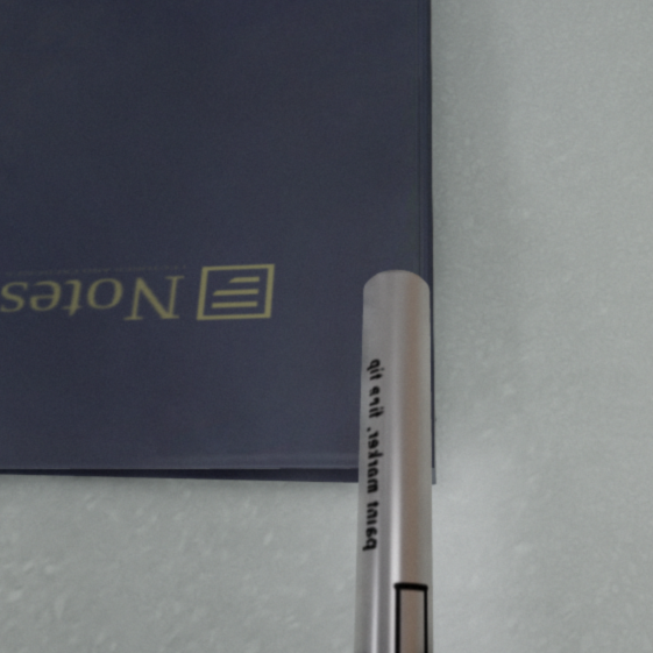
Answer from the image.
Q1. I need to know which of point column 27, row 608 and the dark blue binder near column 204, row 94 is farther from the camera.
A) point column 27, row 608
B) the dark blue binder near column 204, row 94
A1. B) the dark blue binder near column 204, row 94

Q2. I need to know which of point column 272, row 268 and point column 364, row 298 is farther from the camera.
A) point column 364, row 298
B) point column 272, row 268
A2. B) point column 272, row 268

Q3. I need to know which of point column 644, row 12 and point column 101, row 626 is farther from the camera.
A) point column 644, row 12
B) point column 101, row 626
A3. A) point column 644, row 12

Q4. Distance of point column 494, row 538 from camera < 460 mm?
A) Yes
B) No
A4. A) Yes

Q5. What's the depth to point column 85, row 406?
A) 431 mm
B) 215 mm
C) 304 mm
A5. C) 304 mm

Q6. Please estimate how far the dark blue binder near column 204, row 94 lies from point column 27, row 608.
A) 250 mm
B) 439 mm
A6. A) 250 mm

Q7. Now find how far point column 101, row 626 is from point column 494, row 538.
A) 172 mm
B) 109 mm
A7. A) 172 mm

